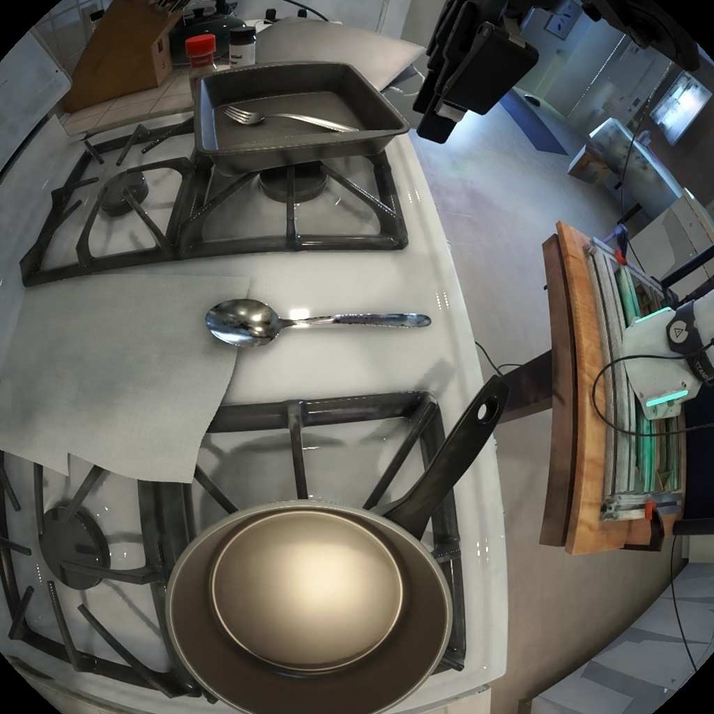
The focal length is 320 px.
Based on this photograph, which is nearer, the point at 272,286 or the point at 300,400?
the point at 300,400

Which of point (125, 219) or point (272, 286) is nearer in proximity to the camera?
point (272, 286)

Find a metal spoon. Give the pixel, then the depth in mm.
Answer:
(265, 323), 258 mm

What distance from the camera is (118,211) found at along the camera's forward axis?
28.6cm

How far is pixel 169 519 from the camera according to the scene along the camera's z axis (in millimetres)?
189

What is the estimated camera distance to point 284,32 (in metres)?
0.42

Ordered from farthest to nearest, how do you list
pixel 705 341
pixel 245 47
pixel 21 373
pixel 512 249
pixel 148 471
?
pixel 512 249 > pixel 245 47 > pixel 705 341 > pixel 21 373 > pixel 148 471

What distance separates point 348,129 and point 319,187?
0.09 meters

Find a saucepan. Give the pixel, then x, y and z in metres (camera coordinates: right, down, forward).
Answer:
[346,593], at (-0.007, 0.159, 0.175)

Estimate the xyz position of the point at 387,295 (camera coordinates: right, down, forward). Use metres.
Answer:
(0.028, -0.056, 0.288)

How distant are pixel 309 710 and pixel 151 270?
0.38 meters

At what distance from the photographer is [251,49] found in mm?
322

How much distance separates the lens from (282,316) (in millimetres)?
265

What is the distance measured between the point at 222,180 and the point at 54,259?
0.812 ft

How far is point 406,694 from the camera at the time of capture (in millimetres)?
110

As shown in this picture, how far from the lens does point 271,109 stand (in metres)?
0.32

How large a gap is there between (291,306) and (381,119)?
0.821 ft

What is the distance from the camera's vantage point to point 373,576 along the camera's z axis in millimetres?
181

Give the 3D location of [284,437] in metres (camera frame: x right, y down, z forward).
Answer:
(-0.059, 0.066, 0.252)

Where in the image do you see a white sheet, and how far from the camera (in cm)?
[129,366], 21.6 cm

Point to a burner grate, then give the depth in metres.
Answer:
(351, 408), 0.241 metres
